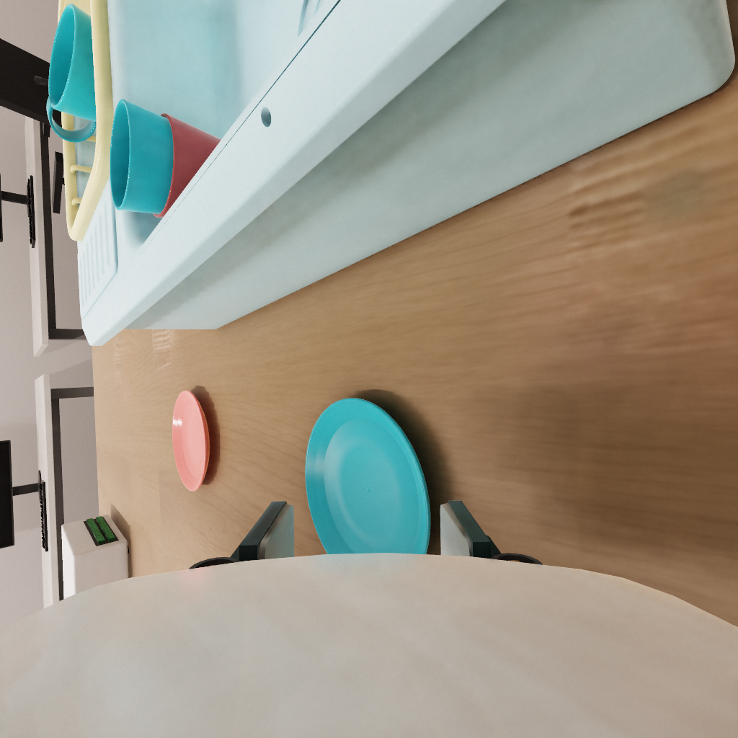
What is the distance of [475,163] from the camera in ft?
0.440

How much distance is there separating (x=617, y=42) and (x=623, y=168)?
0.049 meters

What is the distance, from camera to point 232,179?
0.114 m

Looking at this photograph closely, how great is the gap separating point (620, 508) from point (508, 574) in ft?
0.302

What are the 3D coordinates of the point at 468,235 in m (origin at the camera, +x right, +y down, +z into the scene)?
(0.041, -0.056, 0.174)

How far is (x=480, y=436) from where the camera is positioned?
0.566 feet

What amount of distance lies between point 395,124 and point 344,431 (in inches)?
6.33

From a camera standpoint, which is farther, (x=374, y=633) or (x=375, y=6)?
(x=375, y=6)

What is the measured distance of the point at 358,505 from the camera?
22.8 cm

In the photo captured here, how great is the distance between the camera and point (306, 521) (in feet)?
0.900

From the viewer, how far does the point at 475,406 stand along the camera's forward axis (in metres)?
0.174

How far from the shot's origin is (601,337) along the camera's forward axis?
137mm

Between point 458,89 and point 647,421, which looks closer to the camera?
point 458,89

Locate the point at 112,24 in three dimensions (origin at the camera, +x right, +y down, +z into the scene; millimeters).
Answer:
(-130, -174, 210)

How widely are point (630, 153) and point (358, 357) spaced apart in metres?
0.146

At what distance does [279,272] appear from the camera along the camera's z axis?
0.226 metres

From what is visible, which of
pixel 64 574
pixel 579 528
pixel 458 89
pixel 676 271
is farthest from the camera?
pixel 64 574
